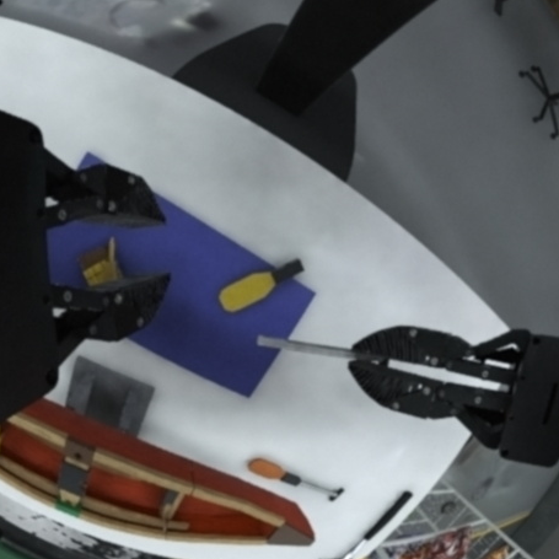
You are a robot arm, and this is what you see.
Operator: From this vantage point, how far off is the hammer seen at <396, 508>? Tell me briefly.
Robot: From the viewpoint of this photo, the hammer seen at <396, 508> is 16.1 in away.
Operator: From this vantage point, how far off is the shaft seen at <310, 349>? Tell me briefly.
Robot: From the viewpoint of this photo, the shaft seen at <310, 349> is 8.8 in away.
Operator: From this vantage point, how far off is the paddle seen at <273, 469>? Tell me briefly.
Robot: From the viewpoint of this photo, the paddle seen at <273, 469> is 12.6 in away.
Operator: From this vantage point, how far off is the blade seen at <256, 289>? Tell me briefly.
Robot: From the viewpoint of this photo, the blade seen at <256, 289> is 10.8 in away.
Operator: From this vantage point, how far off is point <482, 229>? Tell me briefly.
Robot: From the viewpoint of this photo, point <482, 229> is 54.0 in away.
